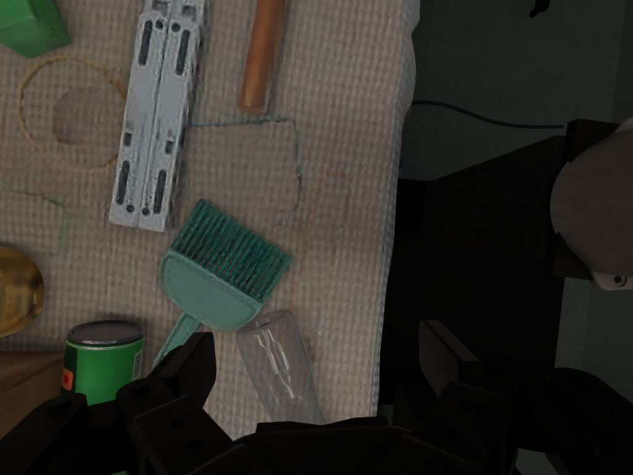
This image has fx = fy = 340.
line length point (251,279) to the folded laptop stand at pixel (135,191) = 15.6cm.
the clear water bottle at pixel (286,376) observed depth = 32.8cm.
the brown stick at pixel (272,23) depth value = 34.7cm.
